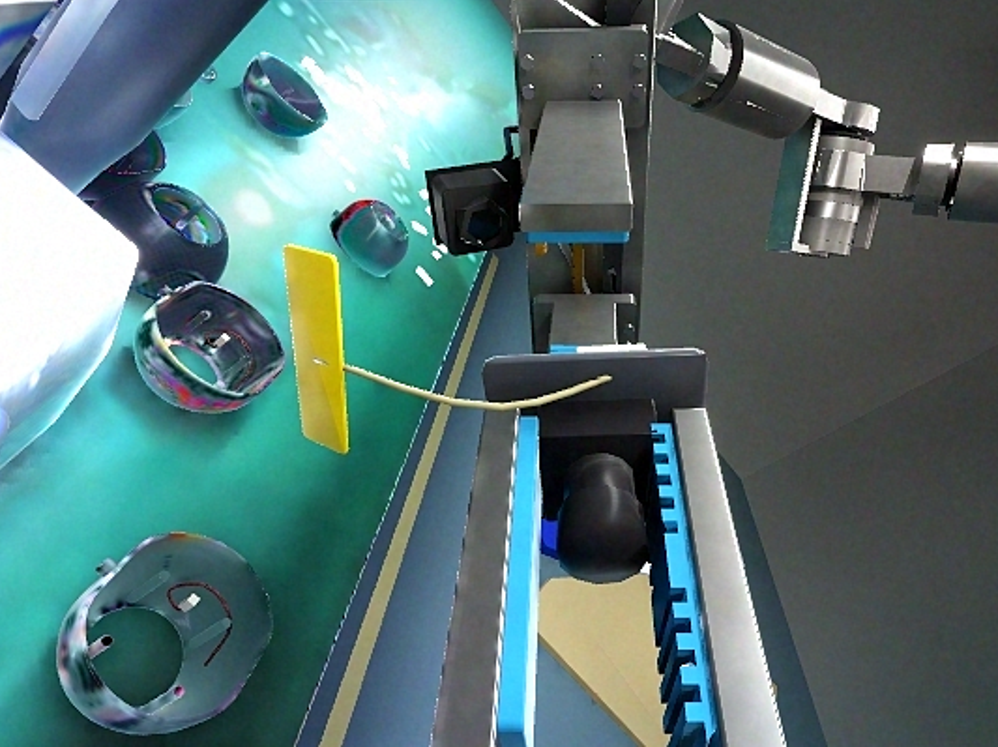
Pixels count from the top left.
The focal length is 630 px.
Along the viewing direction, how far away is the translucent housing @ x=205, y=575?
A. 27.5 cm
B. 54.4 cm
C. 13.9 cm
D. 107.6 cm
A. 27.5 cm
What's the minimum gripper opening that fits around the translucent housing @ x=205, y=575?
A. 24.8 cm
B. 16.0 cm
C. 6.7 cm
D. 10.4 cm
C. 6.7 cm
